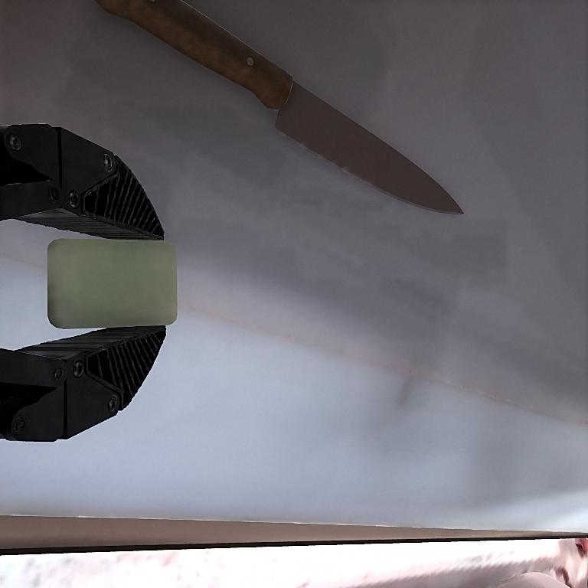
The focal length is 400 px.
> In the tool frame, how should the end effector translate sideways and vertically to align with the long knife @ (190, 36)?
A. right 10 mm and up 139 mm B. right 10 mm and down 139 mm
A
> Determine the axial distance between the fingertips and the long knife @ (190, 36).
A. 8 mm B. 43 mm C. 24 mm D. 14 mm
B
